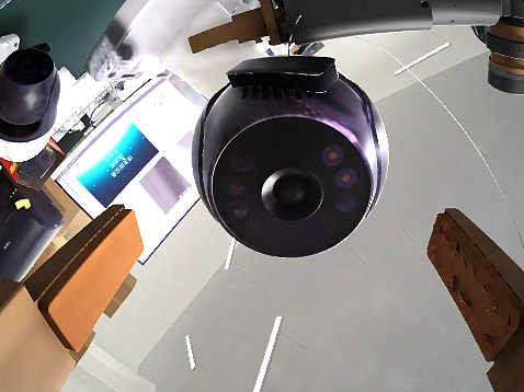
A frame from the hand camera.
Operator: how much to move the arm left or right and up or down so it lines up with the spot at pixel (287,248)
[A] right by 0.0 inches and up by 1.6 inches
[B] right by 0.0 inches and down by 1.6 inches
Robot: [B]
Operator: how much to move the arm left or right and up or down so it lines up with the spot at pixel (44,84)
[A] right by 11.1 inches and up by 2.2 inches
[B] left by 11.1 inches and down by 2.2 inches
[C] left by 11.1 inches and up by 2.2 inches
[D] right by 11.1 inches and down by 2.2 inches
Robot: [C]
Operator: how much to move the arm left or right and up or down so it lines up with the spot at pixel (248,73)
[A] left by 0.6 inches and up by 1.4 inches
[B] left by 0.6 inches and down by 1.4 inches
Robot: [A]
